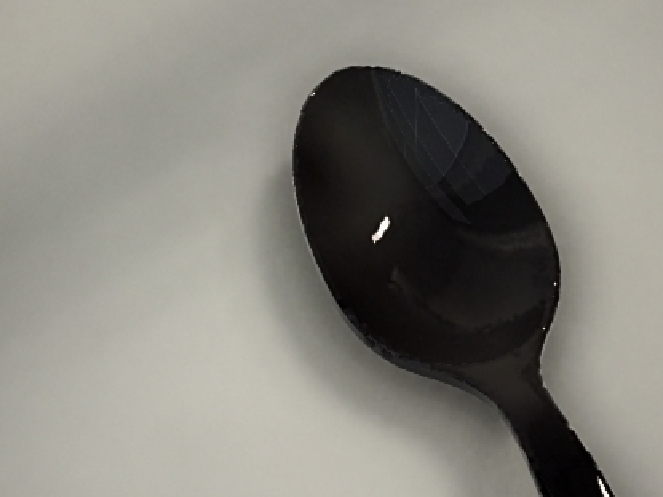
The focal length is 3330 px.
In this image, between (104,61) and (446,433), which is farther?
(104,61)

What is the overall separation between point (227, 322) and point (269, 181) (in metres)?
0.024

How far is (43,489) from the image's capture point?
0.414 m

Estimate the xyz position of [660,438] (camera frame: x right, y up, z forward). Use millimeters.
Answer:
(41, -24, 417)

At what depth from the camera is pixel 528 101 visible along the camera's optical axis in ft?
1.478

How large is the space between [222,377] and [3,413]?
28 mm

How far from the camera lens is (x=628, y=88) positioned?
452 millimetres

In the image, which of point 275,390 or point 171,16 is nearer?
point 275,390

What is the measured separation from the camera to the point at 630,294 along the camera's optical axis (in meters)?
0.431

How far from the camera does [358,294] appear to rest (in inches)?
16.71

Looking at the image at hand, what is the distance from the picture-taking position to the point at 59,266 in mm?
435

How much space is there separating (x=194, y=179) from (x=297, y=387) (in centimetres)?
3.7

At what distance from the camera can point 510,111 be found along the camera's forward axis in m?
0.450

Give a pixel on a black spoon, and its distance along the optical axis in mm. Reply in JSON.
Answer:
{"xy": [470, 261], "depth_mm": 432}

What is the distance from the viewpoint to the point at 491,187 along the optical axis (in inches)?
17.07

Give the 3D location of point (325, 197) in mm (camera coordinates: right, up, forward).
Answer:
(-1, 7, 433)

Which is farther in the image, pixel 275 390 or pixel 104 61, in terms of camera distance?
pixel 104 61

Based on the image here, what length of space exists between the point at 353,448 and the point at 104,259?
0.044 m
